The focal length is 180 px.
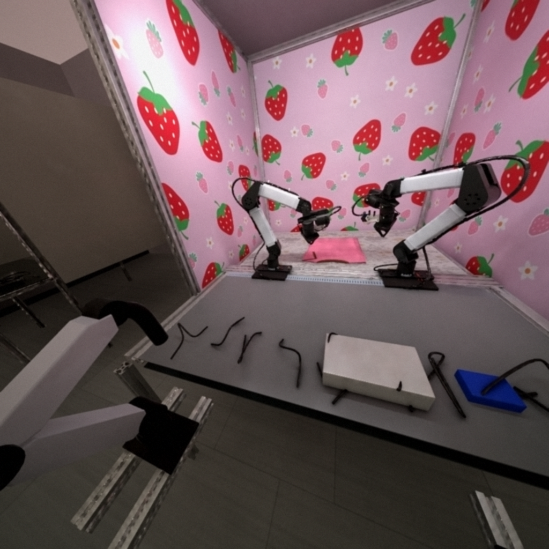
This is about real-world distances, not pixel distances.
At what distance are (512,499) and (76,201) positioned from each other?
2.938 metres

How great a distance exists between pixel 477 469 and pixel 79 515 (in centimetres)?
137.9

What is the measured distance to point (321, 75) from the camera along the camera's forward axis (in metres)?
1.135

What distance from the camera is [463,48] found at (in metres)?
0.923

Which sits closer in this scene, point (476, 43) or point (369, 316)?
point (369, 316)

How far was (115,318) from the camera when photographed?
26.4 cm

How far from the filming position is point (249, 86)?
48.49 inches

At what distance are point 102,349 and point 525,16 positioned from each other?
157.7 cm

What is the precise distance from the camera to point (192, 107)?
30.66 inches

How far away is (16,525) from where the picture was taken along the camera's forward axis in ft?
2.567

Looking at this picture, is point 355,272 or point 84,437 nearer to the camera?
point 84,437

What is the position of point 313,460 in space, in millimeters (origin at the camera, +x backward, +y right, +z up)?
(-859, 188, -897)

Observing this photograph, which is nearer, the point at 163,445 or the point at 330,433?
the point at 163,445

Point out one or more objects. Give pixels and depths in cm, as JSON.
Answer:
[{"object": "white rectangular box", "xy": [346, 353], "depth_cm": 44.2}]

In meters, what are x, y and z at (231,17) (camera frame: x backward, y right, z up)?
(-0.887, -0.213, 1.279)

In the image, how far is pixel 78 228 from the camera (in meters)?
1.391

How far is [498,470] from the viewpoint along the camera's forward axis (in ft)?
1.029

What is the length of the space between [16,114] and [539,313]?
2708mm
